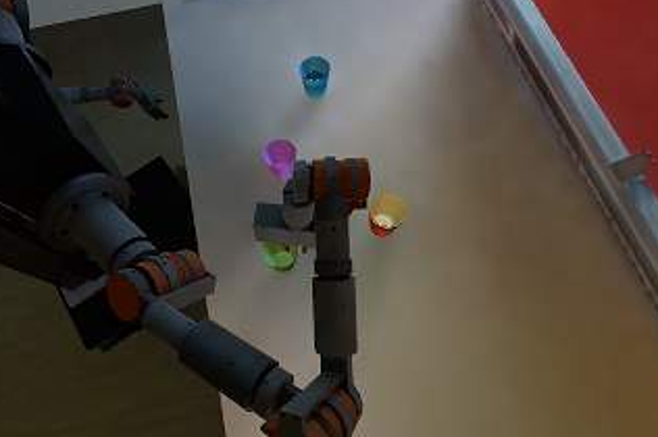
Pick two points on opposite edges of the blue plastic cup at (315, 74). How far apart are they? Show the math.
Real size ≈ 10.1 cm
Edge pixels: (315, 56), (315, 97)
Size in pixels = 97 - 56 = 41 px
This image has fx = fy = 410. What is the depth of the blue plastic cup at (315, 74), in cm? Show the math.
Depth = focal length × real size / size in pixels = 410 × 10.1 / 41 = 101.0 cm
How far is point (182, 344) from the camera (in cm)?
56.7
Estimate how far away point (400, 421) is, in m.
0.792
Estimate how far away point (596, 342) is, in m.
0.812
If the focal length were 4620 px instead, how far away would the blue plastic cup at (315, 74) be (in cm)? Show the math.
Depth = focal length × real size / size in pixels = 4620 × 10.1 / 41 = 1138.1 cm
